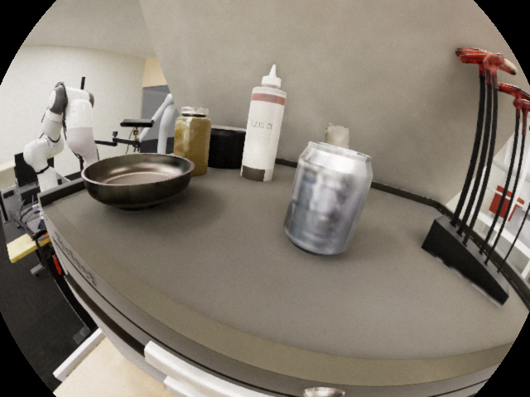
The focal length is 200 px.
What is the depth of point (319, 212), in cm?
14.1
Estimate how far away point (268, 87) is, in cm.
27.8
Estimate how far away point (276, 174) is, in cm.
39.0
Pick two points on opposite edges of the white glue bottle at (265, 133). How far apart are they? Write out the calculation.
Physical size ≈ 5.2 cm
Edges: (246, 130), (278, 135)
Size in the image = √((278 − 246)² + (135 − 130)²) = 32 px
